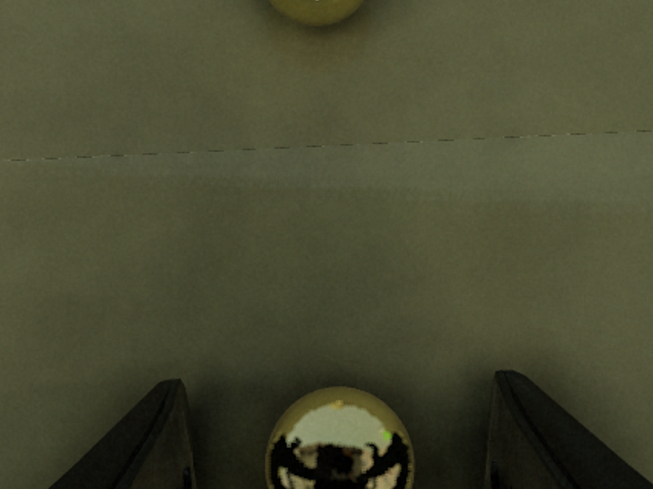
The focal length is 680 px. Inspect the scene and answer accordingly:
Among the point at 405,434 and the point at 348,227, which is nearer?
the point at 405,434

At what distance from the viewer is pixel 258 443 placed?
0.103 m

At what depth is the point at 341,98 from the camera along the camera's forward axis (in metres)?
0.118

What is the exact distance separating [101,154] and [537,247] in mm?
75

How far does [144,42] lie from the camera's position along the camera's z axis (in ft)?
0.400

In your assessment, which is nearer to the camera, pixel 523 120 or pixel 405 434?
pixel 405 434

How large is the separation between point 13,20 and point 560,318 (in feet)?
0.360

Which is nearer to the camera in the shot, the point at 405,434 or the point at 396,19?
the point at 405,434

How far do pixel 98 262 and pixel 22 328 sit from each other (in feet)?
0.051

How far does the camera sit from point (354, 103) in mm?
118

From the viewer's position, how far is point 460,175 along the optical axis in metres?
0.114

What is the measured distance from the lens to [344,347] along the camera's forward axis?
107mm

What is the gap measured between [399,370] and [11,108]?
0.265 feet

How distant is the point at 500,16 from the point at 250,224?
5.9 centimetres

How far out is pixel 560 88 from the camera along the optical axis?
0.118 metres

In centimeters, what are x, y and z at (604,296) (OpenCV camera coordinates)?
(4.4, 0.8, 10.8)

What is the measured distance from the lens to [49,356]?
0.107 metres

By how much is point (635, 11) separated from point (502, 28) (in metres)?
0.025

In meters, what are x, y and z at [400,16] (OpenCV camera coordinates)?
(0.014, -0.042, 0.123)

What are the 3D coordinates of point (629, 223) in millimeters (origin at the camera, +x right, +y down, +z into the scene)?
(50, -4, 112)

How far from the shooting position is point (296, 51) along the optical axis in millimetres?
121
